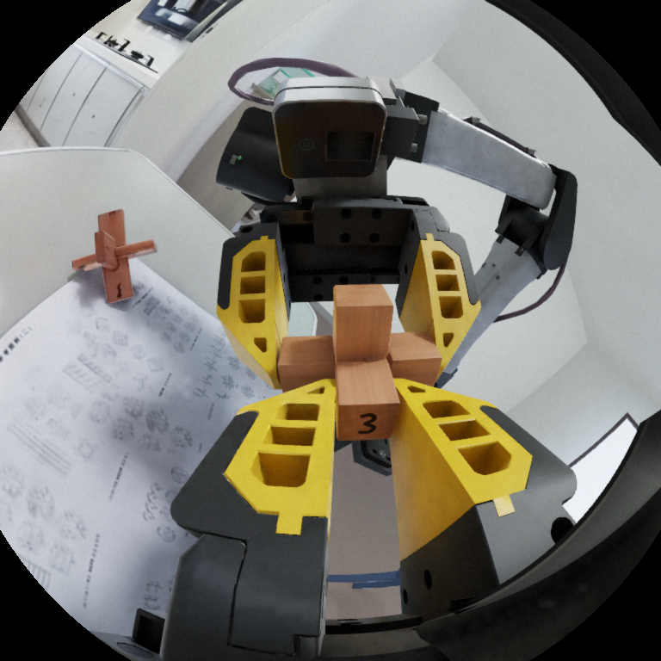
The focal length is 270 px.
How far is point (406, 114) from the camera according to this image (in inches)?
3.07

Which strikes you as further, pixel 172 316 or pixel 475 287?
pixel 172 316

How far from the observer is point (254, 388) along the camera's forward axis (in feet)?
0.94

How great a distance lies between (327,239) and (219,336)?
0.21 m

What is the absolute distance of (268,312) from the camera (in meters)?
0.10

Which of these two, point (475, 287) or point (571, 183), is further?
point (571, 183)

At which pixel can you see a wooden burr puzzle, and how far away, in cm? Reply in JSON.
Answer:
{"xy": [109, 250], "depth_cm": 16.4}

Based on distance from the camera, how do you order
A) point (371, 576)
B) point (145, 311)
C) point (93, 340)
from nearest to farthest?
point (93, 340), point (145, 311), point (371, 576)

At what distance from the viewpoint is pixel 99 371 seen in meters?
0.15

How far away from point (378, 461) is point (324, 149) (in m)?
0.37

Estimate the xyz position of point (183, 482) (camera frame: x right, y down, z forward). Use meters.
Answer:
(-0.110, 0.114, 0.155)

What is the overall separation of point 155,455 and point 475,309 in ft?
0.73

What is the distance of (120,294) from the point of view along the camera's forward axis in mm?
192

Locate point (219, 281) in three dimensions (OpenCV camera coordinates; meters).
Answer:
(-0.048, -0.021, 0.107)

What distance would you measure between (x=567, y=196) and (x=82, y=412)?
48.8cm

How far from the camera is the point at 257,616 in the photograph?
0.64 inches

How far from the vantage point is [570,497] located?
0.03 metres

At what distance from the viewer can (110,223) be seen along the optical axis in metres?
0.18
